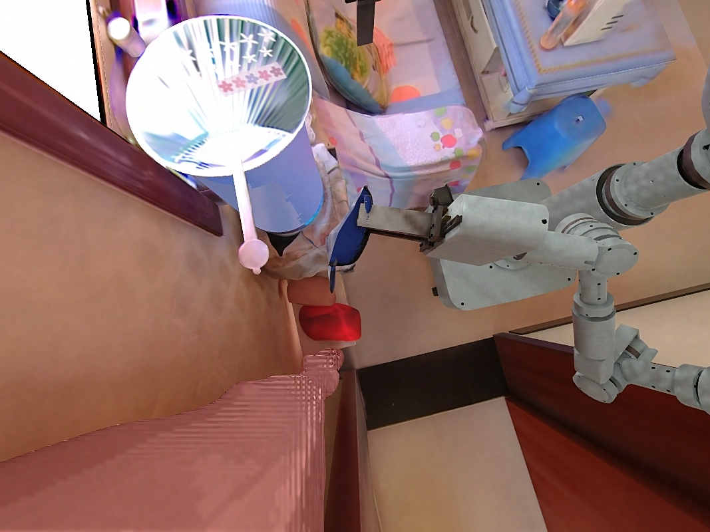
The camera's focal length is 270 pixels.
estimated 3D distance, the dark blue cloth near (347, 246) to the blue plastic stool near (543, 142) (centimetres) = 150.1
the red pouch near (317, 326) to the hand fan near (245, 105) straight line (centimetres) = 68.7
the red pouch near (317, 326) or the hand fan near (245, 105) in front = hand fan
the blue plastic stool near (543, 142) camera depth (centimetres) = 133.5
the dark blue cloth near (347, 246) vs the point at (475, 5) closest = dark blue cloth near (347, 246)
